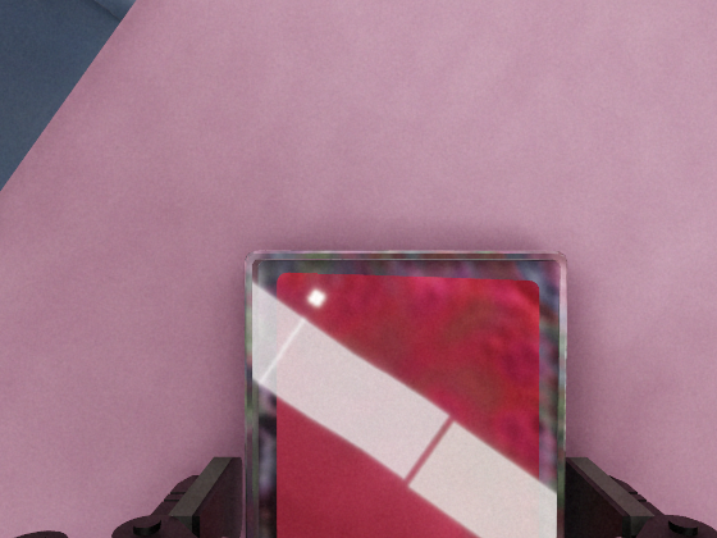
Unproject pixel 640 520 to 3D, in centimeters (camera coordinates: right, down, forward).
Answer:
(5.7, 5.1, 10.7)

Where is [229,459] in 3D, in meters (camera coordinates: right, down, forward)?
(-0.033, 0.050, 0.140)

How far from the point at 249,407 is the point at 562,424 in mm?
78

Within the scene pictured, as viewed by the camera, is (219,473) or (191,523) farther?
(219,473)

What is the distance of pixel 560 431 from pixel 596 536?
2.4 centimetres

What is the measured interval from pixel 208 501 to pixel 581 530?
87 mm

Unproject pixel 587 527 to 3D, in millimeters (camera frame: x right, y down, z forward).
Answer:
(53, 60, 124)

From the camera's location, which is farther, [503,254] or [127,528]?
[503,254]

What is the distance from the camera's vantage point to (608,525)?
4.45 inches

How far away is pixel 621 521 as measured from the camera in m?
0.11

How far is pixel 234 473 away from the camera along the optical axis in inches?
5.39

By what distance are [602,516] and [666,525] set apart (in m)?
0.02

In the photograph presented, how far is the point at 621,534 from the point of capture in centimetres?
10.7

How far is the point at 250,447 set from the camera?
0.435 feet

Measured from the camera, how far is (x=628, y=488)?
0.13m

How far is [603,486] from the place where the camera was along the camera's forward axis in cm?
12.2

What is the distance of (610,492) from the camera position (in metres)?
0.12

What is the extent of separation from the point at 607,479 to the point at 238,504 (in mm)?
92

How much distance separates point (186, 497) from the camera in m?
0.12

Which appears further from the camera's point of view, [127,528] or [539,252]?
[539,252]
